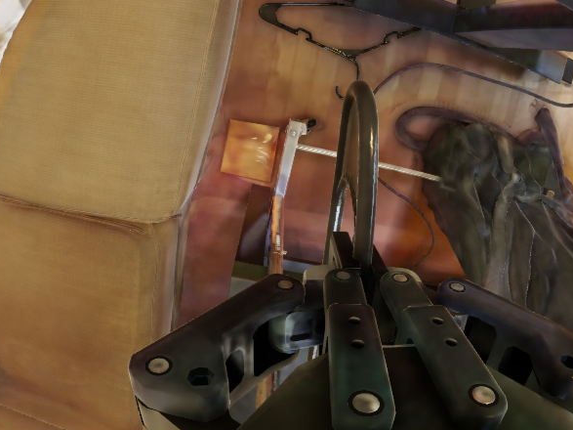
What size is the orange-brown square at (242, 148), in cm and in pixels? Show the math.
Actual size ≈ 12.2 cm
Edge pixels: (225, 145), (275, 154)
Apparent size = √((275 - 225)² + (154 - 145)²) = 51 px
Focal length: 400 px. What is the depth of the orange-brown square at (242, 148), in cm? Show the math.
Depth = focal length · actual size / apparent size = 400 · 12.2 / 51 = 95.7 cm
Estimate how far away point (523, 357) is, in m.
0.11
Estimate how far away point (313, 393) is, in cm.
8.2
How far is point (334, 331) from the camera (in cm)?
9.1
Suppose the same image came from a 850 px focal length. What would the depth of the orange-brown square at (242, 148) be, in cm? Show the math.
Depth = focal length · actual size / apparent size = 850 · 12.2 / 51 = 203.3 cm
